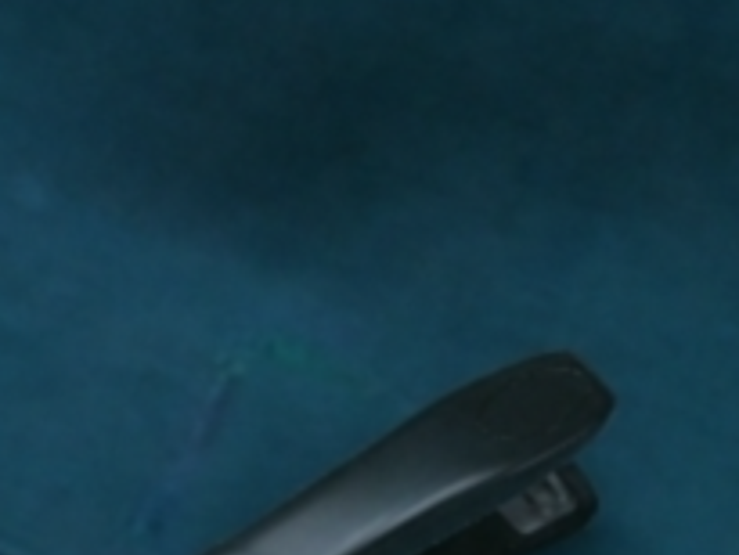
the surface at (452,491) z-depth = 21.8 inches.
depth of the surface at (513,463) = 22.0 inches.
estimated depth of the black stapler seen at (365,535) = 21.5 inches.
true distance the black stapler seen at (365,535) to the surface at (481,488) = 1.2 inches.
the surface at (481,488) range from camera = 21.8 inches.
